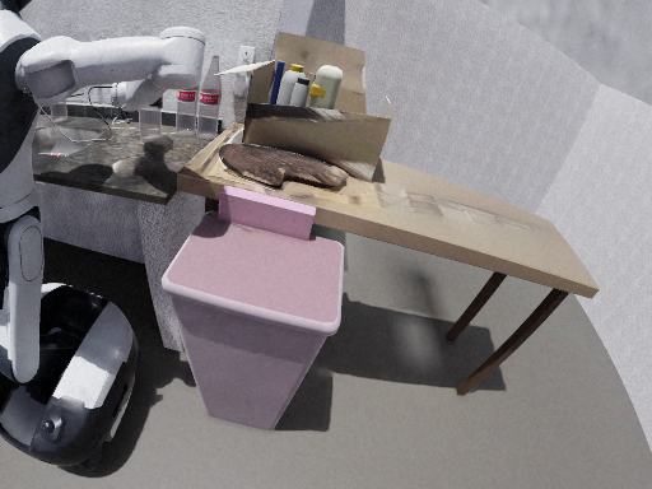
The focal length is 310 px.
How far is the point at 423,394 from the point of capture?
4.786ft

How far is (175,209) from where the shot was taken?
0.933 meters

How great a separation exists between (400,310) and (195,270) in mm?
1521

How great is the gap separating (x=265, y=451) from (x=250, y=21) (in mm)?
1654

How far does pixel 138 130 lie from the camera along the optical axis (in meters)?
1.046

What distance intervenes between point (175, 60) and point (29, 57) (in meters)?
0.308

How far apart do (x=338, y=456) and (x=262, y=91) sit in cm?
145.6

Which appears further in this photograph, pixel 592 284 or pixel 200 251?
pixel 592 284

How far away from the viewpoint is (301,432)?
1178 millimetres

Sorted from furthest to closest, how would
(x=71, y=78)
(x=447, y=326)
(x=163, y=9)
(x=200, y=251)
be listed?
(x=447, y=326), (x=163, y=9), (x=200, y=251), (x=71, y=78)

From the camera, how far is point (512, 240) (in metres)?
0.968

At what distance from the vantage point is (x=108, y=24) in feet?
2.763

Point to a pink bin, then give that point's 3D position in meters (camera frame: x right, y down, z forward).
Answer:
(252,261), at (-0.167, 0.039, 0.702)

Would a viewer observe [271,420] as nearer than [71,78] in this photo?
No

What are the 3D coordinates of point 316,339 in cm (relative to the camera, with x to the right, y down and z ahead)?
(-2.1, 20.5, 65.8)

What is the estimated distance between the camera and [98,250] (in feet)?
5.230

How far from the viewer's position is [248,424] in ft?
3.681

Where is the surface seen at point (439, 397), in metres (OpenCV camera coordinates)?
(0.604, 0.813, 1.456)
